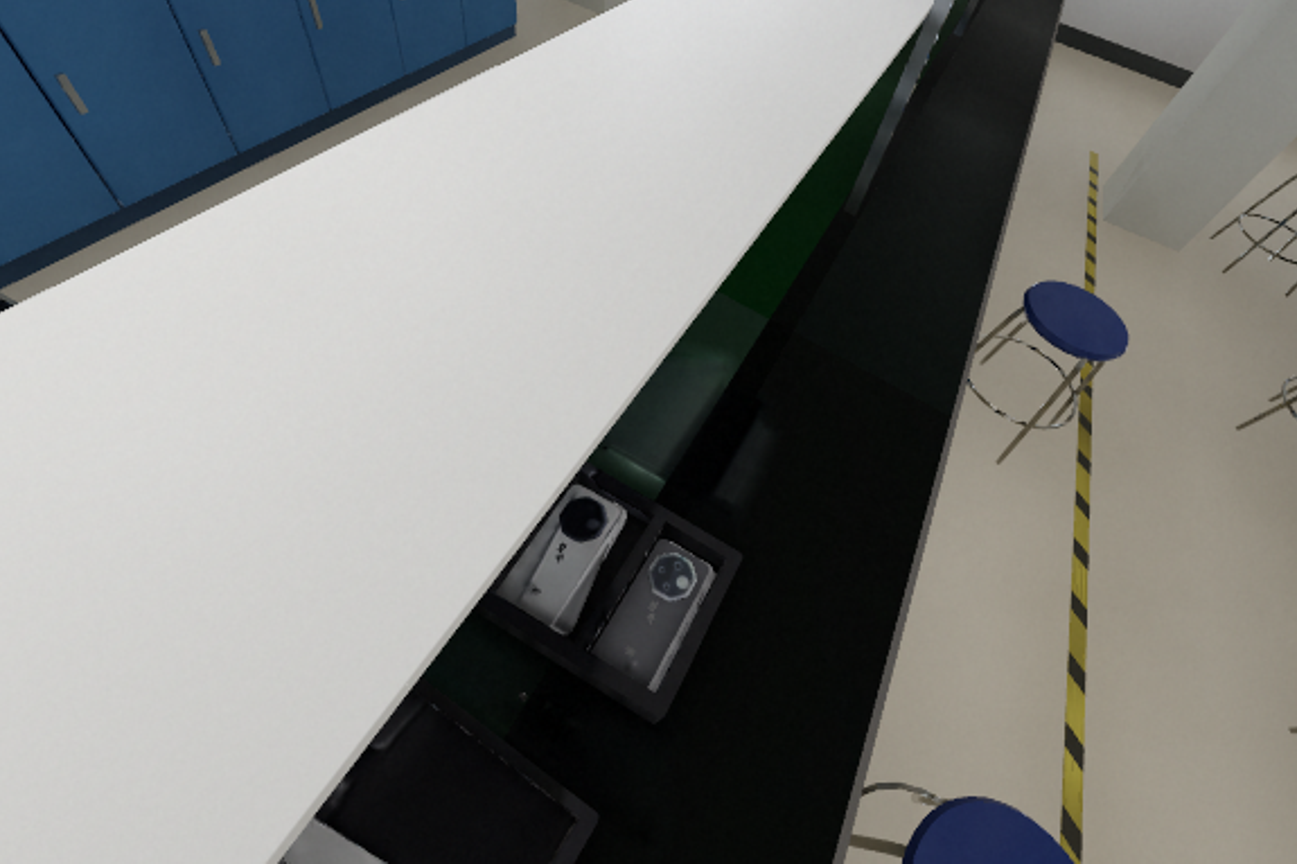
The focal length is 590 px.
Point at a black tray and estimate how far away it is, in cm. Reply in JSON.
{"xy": [659, 522], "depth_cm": 75.6}
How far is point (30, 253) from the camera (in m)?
1.667
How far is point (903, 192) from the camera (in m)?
1.455
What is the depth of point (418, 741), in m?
0.595
